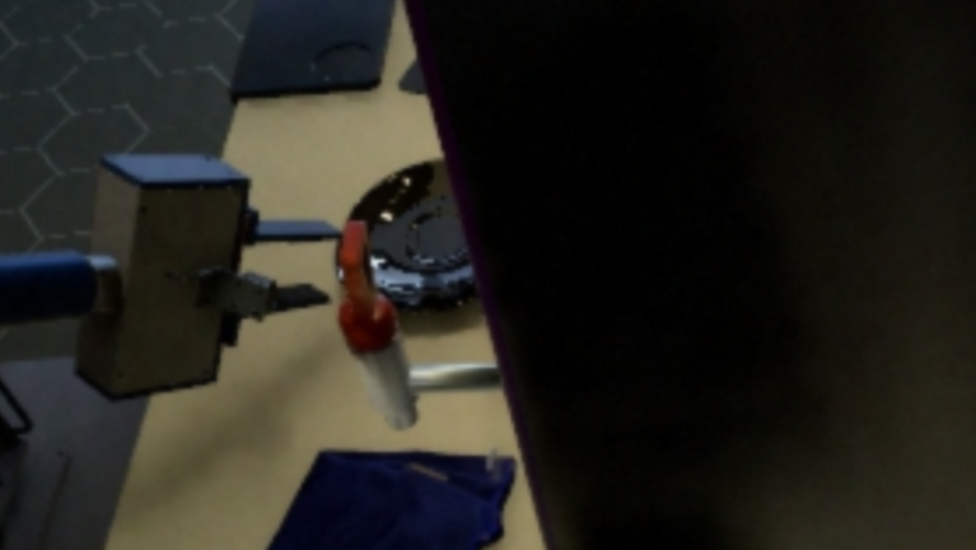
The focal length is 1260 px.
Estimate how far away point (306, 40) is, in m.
1.257
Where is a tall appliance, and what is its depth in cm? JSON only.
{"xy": [844, 289], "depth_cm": 47.3}
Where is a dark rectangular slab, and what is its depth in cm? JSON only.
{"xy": [306, 47], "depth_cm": 125.0}
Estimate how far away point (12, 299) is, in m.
0.740
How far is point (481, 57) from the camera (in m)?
0.389
